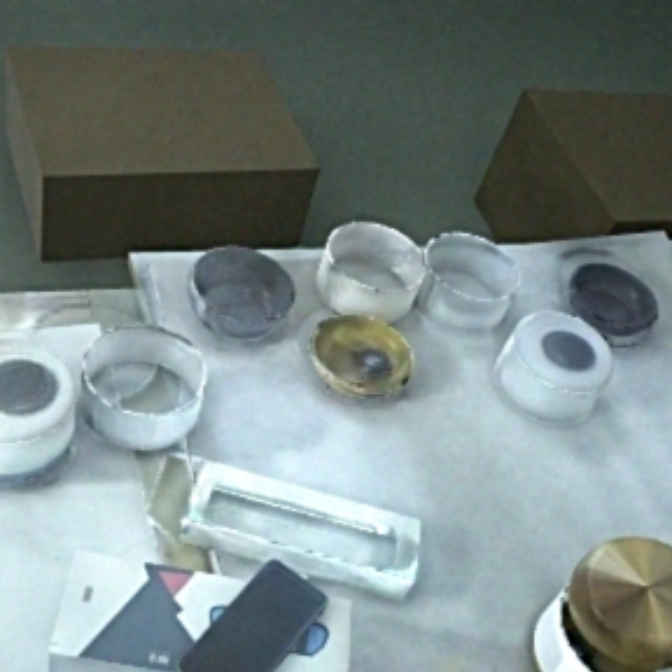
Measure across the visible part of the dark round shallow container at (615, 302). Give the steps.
Real span: about 14.1 cm
Edge pixels: (569, 280), (652, 321)
Span in pixels = sqrt((652 - 569)^2 + (321 - 280)^2) = 93 px
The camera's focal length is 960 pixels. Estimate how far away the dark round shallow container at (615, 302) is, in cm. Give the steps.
Depth = focal length * real span / span in pixels = 960 * 14.1 / 93 = 145.5 cm
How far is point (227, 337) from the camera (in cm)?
123.9
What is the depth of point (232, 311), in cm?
128.8
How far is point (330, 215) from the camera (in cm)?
206.4
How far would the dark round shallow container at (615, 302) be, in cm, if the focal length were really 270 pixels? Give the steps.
Depth = focal length * real span / span in pixels = 270 * 14.1 / 93 = 40.9 cm
